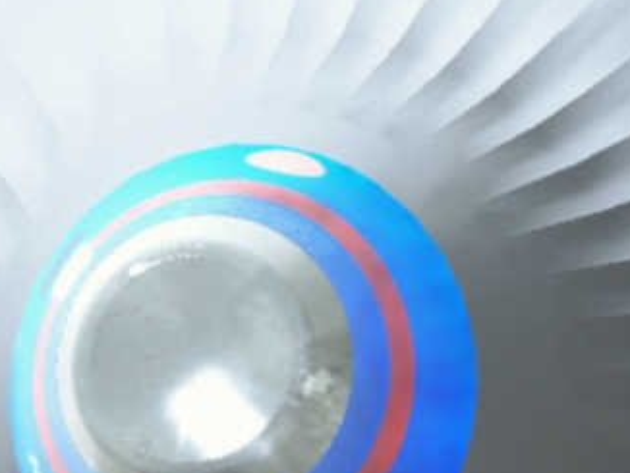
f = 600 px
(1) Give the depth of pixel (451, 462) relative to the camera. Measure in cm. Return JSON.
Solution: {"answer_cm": 9.5}
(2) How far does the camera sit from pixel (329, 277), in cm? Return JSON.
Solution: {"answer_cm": 14.6}
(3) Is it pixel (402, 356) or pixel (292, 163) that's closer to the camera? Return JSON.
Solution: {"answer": "pixel (292, 163)"}
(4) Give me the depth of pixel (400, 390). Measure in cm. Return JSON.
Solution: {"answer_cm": 11.9}
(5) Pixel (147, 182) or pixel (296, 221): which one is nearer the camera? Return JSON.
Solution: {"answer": "pixel (147, 182)"}
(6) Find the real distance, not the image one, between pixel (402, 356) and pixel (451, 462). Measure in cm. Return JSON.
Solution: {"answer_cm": 2.8}
